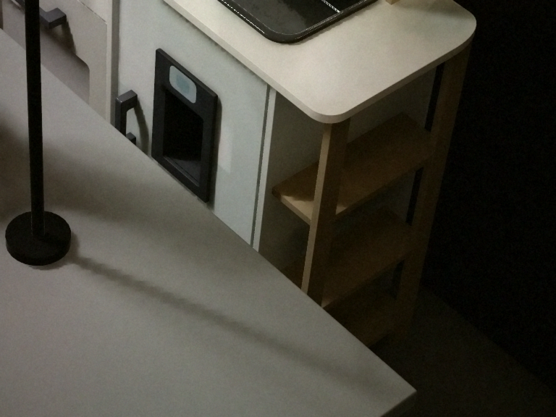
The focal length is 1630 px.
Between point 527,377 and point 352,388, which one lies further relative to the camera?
point 527,377

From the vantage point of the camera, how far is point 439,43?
185.7 centimetres

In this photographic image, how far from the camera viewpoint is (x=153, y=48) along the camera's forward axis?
6.483 feet

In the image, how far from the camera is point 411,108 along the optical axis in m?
2.066

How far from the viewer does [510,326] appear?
2298 millimetres

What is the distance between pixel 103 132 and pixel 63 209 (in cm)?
13.2

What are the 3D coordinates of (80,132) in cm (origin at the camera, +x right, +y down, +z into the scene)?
(-22.7, -8.7, 187.4)

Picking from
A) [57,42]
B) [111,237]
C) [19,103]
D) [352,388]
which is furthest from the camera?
[57,42]

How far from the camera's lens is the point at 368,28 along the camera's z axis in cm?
186.6

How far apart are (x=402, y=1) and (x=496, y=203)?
0.639 m

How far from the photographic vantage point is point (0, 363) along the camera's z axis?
163.1 cm

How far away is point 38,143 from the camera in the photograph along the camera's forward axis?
1640mm

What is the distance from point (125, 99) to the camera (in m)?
2.046

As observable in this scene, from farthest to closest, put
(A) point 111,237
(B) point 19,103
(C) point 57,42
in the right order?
1. (C) point 57,42
2. (B) point 19,103
3. (A) point 111,237

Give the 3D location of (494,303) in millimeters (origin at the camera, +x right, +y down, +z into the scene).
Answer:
(308, 136, 2326)

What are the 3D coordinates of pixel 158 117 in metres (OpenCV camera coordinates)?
(-0.148, -0.113, 2.027)

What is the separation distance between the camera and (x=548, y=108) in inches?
103.73

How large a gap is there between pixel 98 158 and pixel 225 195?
0.213m

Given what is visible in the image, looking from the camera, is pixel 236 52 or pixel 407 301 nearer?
pixel 236 52

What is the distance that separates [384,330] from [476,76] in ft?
2.059

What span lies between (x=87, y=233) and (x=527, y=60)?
1.170 metres

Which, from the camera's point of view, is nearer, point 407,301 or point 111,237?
point 111,237

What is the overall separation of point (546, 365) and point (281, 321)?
2.198ft
